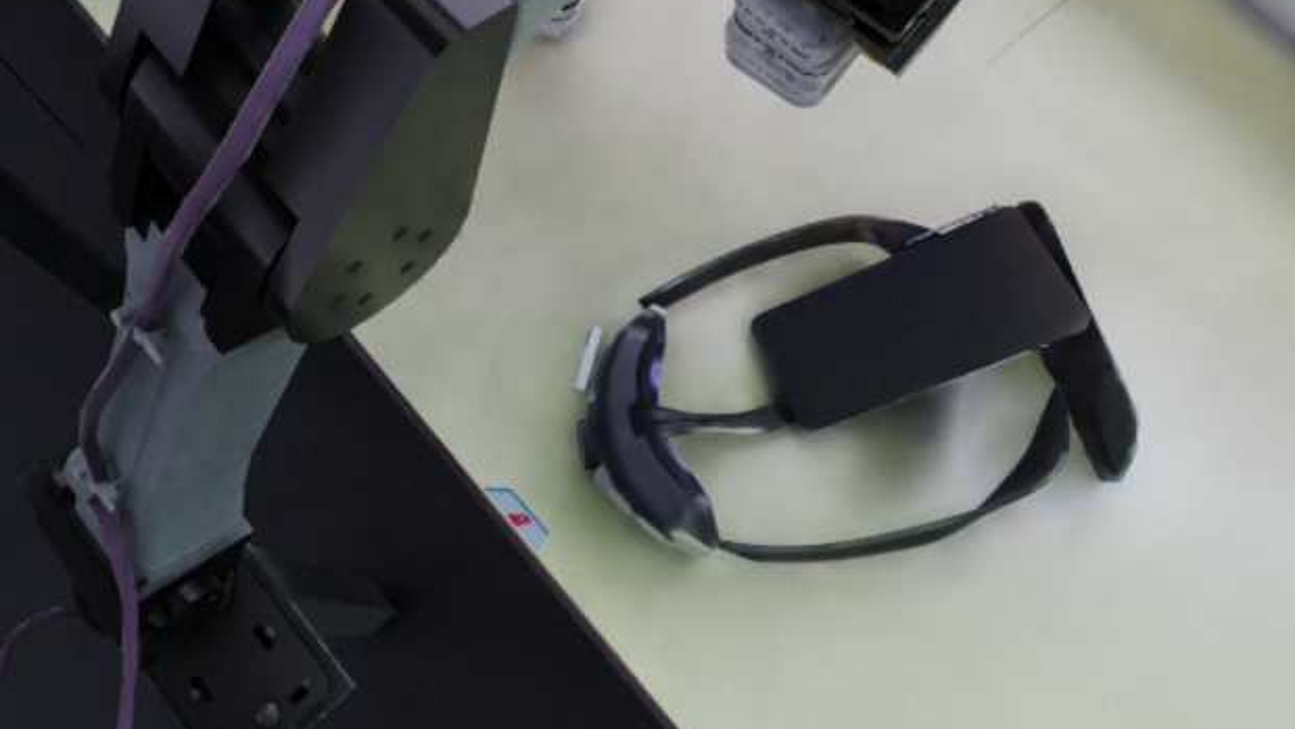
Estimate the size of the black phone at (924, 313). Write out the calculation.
Physical size ≈ 16.0 cm
Edge pixels: (773, 374), (1054, 261)
Size in pixels = √((1054 - 773)² + (374 - 261)²) = 303 px
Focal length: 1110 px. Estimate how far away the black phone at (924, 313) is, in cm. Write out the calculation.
Distance = focal length · physical size / size in pixels = 1110 · 16.0 / 303 = 58.6 cm
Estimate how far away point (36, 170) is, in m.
1.53
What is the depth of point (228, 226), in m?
0.29
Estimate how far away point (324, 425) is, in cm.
140.9
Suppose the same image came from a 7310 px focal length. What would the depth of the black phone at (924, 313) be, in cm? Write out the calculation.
Distance = focal length · physical size / size in pixels = 7310 · 16.0 / 303 = 386.0 cm
